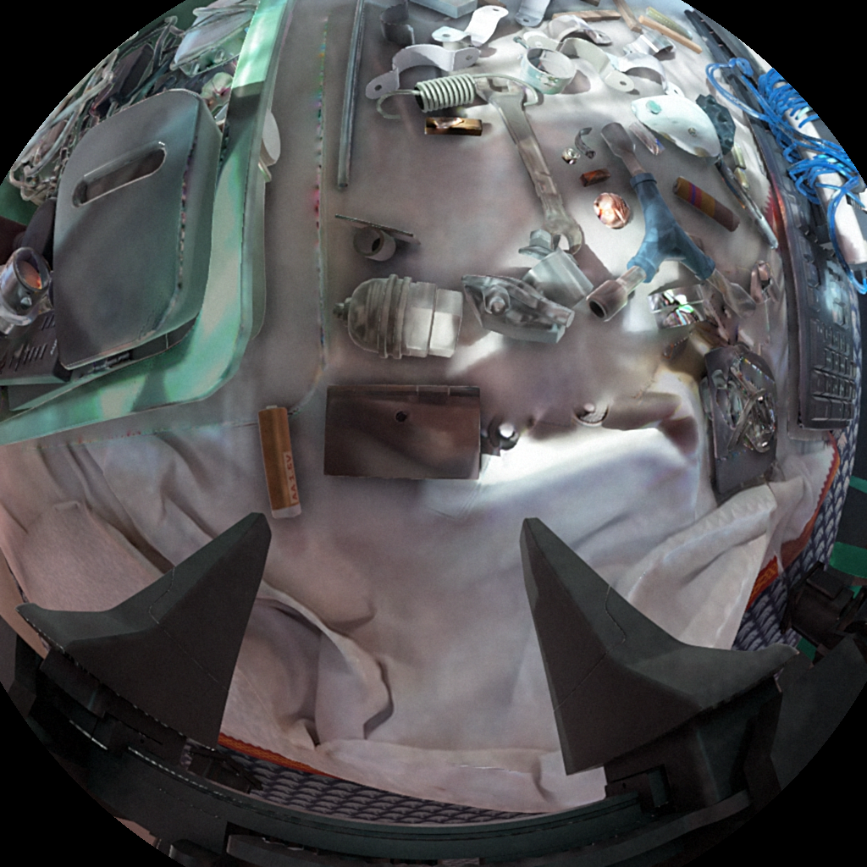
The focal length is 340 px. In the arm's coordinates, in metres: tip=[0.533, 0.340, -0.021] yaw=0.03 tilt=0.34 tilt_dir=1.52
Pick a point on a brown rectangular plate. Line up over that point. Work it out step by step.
Brown rectangular plate: at (367, 451)
Where the gripper would land: (401, 478)
Gap right in the image ≈ -0.014 m
Gap up in the image ≈ 0.015 m
Image right, in the arm's axes = (cos(yaw), sin(yaw)) = (cos(0.03), sin(0.03)) = (1.000, 0.030)
Image up, in the arm's axes = (-sin(yaw), cos(yaw)) = (-0.030, 1.000)
Move = gap right × image right + gap up × image up = -0.014 × (1.000, 0.030) + 0.015 × (-0.030, 1.000) = (-0.014, 0.015) m
New position = tip + move = (0.533, 0.340) + (-0.014, 0.015) = (0.519, 0.355) m
Length of the move = √((-0.014)² + 0.015²) = 0.021 m
Lined up already (within 0.02 m)? 0.021 ≥ 0.02, so no
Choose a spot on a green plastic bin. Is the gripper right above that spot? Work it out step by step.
Green plastic bin: at (181, 374)
Where the gripper would land: (401, 478)
Gap right in the image ≈ -0.066 m
Gap up in the image ≈ 0.049 m
Image right, in the arm's axes = (cos(yaw), sin(yaw)) = (cos(0.03), sin(0.03)) = (1.000, 0.030)
Image up, in the arm's axes = (-sin(yaw), cos(yaw)) = (-0.030, 1.000)
Move = gap right × image right + gap up × image up = -0.066 × (1.000, 0.030) + 0.049 × (-0.030, 1.000) = (-0.067, 0.047) m
New position = tip + move = (0.533, 0.340) + (-0.067, 0.047) = (0.466, 0.387) m
Length of the move = √((-0.067)² + 0.047²) = 0.082 m
Lined up (within 0.02 m)? 0.082 ≥ 0.02, so no
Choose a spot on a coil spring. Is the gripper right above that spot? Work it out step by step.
Coil spring: at (436, 99)
Where the gripper would land: (401, 478)
Gap right in the image ≈ 0.016 m
Gap up in the image ≈ 0.199 m
Image right, in the arm's axes = (cos(yaw), sin(yaw)) = (cos(0.03), sin(0.03)) = (1.000, 0.030)
Image up, in the arm's axes = (-sin(yaw), cos(yaw)) = (-0.030, 1.000)
Move = gap right × image right + gap up × image up = 0.016 × (1.000, 0.030) + 0.199 × (-0.030, 1.000) = (0.010, 0.199) m
New position = tip + move = (0.533, 0.340) + (0.010, 0.199) = (0.543, 0.539) m
Length of the move = √(0.010² + 0.199²) = 0.199 m
Lined up (within 0.02 m)? 0.199 ≥ 0.02, so no
